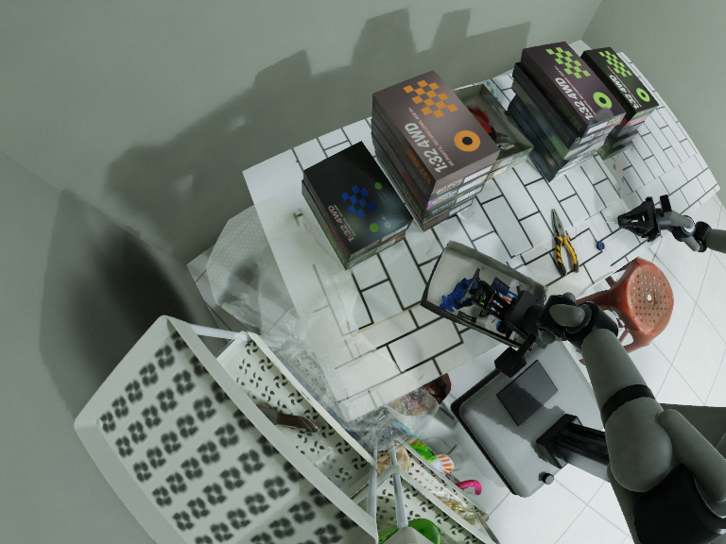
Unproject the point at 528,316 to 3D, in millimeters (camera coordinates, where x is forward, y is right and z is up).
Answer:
(553, 279, -76)

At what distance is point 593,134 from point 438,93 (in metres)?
0.33

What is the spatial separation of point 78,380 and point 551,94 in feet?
3.41

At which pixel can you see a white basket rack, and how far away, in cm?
(400,511), 35.8 cm

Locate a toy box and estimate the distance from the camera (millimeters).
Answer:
(548, 65), 560 millimeters

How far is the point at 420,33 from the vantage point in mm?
1081

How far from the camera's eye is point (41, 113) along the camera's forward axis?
50.7 cm

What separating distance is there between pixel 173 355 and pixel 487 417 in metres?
1.05

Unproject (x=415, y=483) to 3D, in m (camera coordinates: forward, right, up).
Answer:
(0.533, 0.090, -0.362)

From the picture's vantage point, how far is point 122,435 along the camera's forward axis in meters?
0.35

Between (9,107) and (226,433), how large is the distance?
2.633 feet

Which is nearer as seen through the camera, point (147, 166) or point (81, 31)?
point (81, 31)

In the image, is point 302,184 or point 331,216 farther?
point 302,184

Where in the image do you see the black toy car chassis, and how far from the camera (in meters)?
[487,291], 0.673 meters

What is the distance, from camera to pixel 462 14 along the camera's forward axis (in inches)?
42.76

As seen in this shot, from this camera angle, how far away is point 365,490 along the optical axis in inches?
21.34

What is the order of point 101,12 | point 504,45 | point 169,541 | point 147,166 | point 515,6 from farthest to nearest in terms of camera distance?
point 504,45
point 515,6
point 147,166
point 101,12
point 169,541

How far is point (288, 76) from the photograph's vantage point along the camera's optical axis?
94.6 centimetres

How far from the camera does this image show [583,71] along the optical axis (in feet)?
1.83

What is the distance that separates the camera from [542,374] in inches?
44.13
